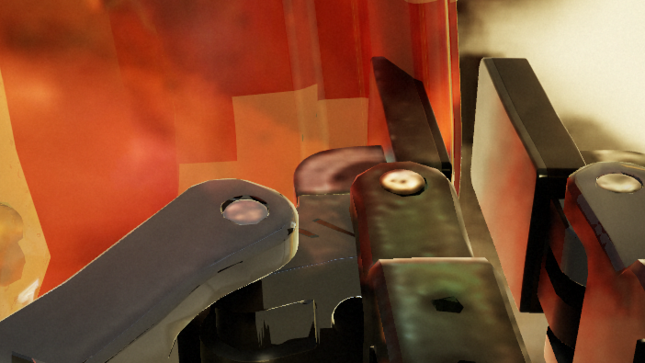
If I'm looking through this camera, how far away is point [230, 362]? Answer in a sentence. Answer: Point [230, 362] has a depth from the camera of 12.4cm.
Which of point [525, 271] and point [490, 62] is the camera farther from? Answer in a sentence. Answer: Looking at point [525, 271] and point [490, 62], the one further back is point [490, 62].
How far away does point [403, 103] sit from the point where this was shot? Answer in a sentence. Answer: From the viewpoint of this photo, point [403, 103] is 15.0cm away.
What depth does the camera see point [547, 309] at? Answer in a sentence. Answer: From the viewpoint of this photo, point [547, 309] is 13.9cm away.
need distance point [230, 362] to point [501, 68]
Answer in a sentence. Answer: In the real scene, point [230, 362] and point [501, 68] are separated by 6.5cm, point to point.
